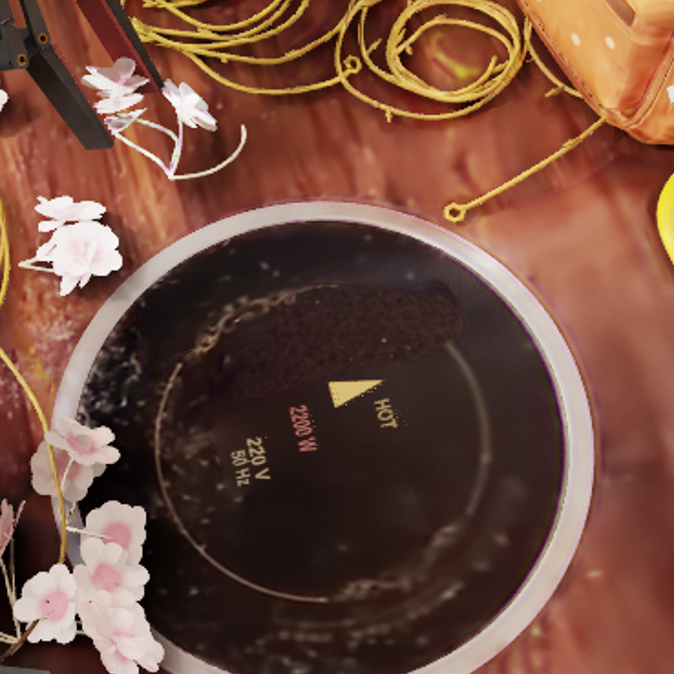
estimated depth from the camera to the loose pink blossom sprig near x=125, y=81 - 979 mm
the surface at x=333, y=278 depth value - 1010 mm
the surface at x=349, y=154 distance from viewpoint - 1048 mm
